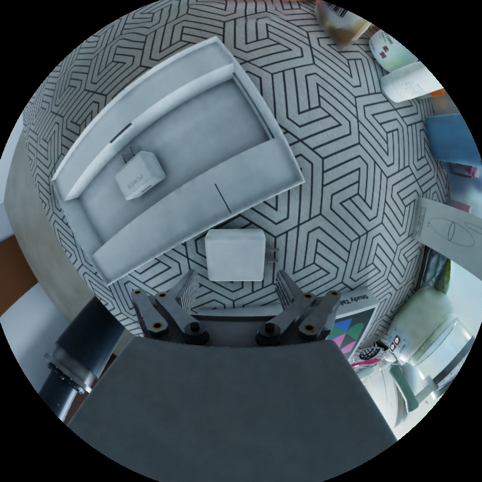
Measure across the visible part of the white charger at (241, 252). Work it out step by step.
True span ~ 5.3 cm
Edges: (241, 229), (241, 281)
Span in pixels = 281 - 229 = 52 px
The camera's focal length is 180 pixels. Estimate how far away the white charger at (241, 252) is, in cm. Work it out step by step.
Distance = focal length * true span / span in pixels = 180 * 5.3 / 52 = 18.3 cm
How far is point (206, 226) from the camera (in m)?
0.148
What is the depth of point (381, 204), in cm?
17.2
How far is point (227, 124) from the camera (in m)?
0.143
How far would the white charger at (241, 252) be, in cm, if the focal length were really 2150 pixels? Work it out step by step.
Distance = focal length * true span / span in pixels = 2150 * 5.3 / 52 = 219.1 cm
